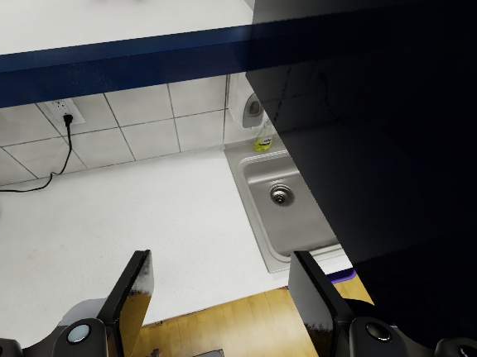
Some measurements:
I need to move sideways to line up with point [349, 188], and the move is 11.5 cm to the right.
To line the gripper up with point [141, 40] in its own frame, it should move 10.0 cm to the left and 16.6 cm up.
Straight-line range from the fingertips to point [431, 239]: 13.2 cm.
